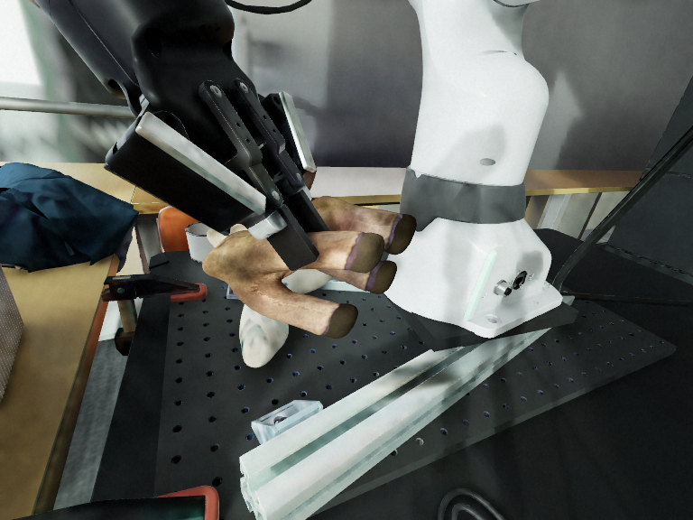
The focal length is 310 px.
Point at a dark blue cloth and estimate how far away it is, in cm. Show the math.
Pixel: (42, 205)
Endpoints: (68, 265), (69, 176)
Span in pixels = √((69 - 68)² + (265 - 176)²) = 89 px
Physical span ≈ 13.8 cm
Depth = focal length × physical span / span in pixels = 310 × 13.8 / 89 = 48.1 cm
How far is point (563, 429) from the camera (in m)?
0.299
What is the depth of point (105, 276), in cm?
46.8
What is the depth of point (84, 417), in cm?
103.9
